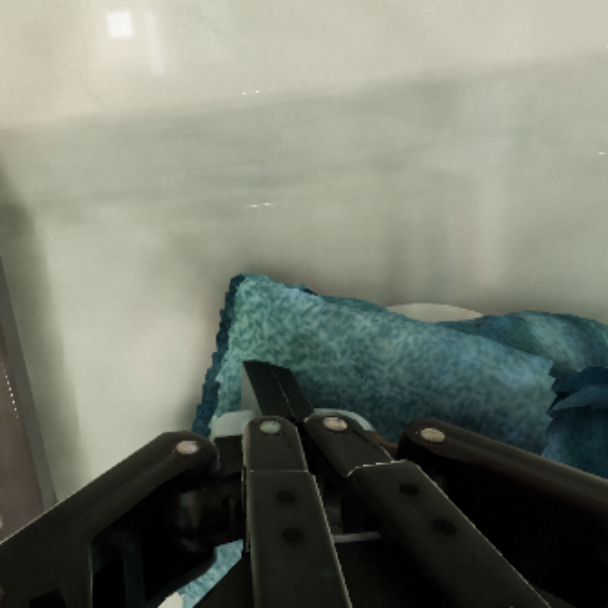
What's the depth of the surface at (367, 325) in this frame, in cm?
15.3
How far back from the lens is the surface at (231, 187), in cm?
17.6
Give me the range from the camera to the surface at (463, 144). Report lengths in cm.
17.9
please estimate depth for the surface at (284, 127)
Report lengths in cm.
15.8
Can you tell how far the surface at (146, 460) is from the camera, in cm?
11.0
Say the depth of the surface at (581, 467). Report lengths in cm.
17.6
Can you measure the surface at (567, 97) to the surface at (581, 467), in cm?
9.9
